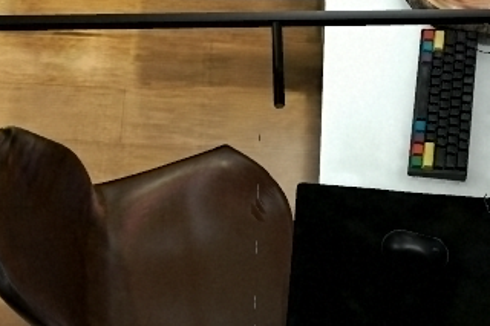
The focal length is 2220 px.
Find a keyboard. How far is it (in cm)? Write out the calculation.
Pixel: (432, 121)
Endpoints: (414, 101), (472, 107)
Span in the image = sqrt((472 - 414)^2 + (107 - 101)^2) = 58 px
Real span: about 10.2 cm
Depth = focal length * real span / span in the image = 2220 * 10.2 / 58 = 390.4 cm
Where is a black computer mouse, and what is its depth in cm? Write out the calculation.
Pixel: (403, 241)
Endpoints: (381, 242), (448, 259)
Span in the image = sqrt((448 - 381)^2 + (259 - 242)^2) = 69 px
Real span: about 11.8 cm
Depth = focal length * real span / span in the image = 2220 * 11.8 / 69 = 379.7 cm
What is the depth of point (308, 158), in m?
4.765
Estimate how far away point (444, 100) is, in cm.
394.9
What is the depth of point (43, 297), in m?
3.876
